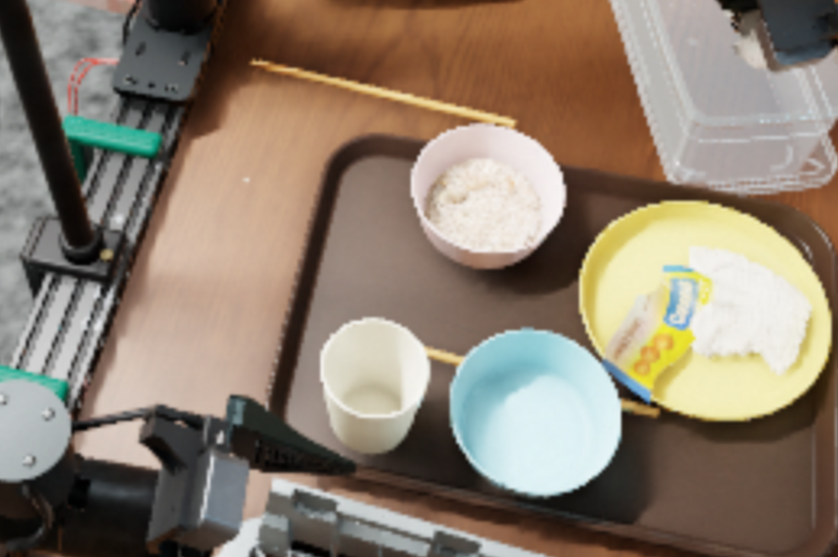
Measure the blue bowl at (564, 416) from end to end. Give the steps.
Physical size ≈ 12.0 cm
Edge pixels: (449, 414), (621, 414)
Size in the image = 621 − 449 = 172 px
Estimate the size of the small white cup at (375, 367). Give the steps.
Physical size ≈ 9.6 cm
Edge pixels: (375, 318), (375, 453)
Size in the image = 453 − 318 = 135 px
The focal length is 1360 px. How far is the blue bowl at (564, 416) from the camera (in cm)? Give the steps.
Depth = focal length × physical size / size in the image = 1360 × 12.0 / 172 = 94.9 cm
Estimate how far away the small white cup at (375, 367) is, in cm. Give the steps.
Depth = focal length × physical size / size in the image = 1360 × 9.6 / 135 = 96.7 cm
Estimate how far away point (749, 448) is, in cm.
98.7
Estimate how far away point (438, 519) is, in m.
0.966
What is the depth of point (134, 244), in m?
1.089
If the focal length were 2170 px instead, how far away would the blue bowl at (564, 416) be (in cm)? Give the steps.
Depth = focal length × physical size / size in the image = 2170 × 12.0 / 172 = 151.4 cm
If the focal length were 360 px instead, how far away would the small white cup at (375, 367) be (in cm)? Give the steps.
Depth = focal length × physical size / size in the image = 360 × 9.6 / 135 = 25.6 cm
